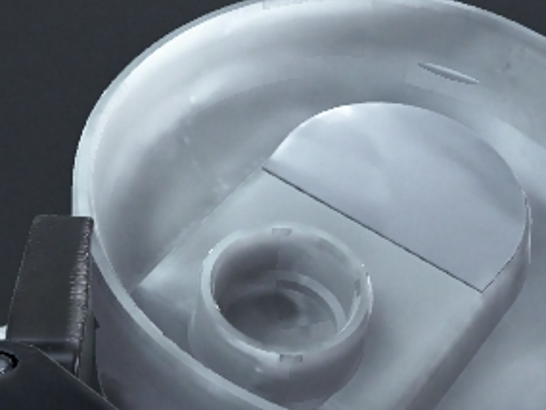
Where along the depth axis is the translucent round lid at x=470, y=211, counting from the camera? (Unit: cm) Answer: 17.5 cm
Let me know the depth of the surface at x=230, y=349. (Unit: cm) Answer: 14.5 cm
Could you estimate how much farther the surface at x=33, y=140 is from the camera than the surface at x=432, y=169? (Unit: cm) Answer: 5.2 cm
